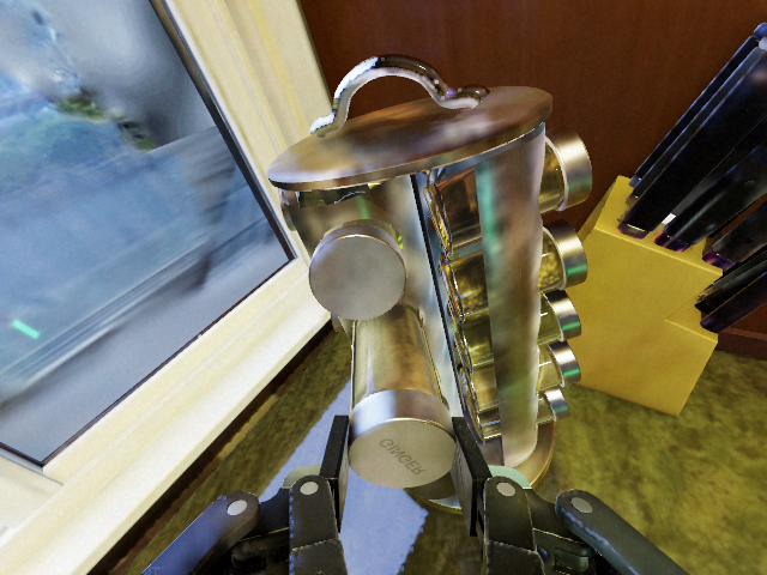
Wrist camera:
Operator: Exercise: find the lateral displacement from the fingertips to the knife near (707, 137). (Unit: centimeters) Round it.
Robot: Maybe 19 cm right.
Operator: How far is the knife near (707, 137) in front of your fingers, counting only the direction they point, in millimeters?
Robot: Approximately 78 mm.
